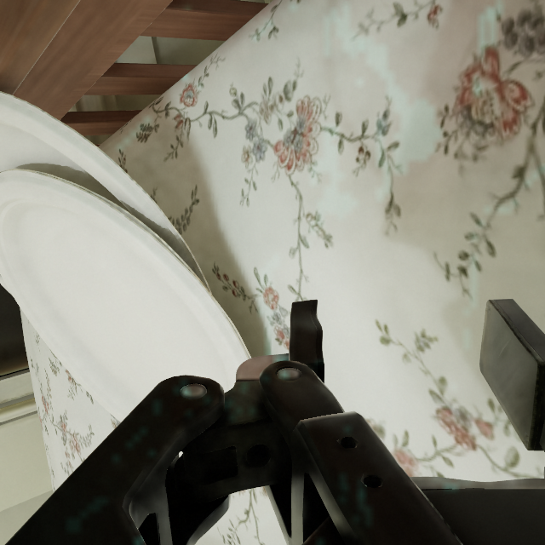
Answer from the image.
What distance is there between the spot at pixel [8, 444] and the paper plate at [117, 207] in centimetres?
66.1 centimetres

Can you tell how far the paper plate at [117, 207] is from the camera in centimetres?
33.7 centimetres

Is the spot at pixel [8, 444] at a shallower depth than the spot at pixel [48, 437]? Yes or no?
no

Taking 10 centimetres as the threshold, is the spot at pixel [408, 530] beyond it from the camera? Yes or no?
no

